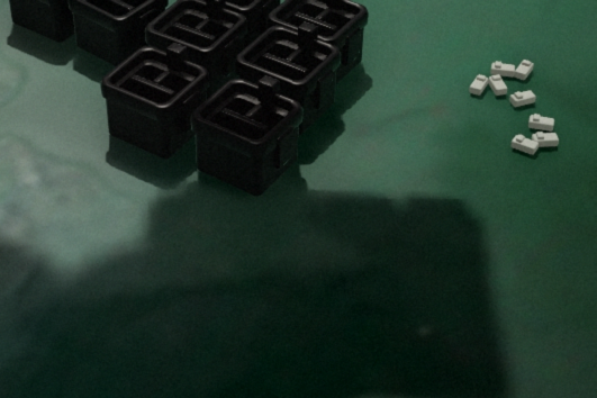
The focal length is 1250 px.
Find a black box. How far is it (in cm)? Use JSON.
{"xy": [150, 115], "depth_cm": 42.8}
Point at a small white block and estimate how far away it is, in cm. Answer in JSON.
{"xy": [544, 123], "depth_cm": 44.9}
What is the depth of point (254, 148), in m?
0.41
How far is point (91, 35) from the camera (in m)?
0.48
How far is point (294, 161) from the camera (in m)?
0.44
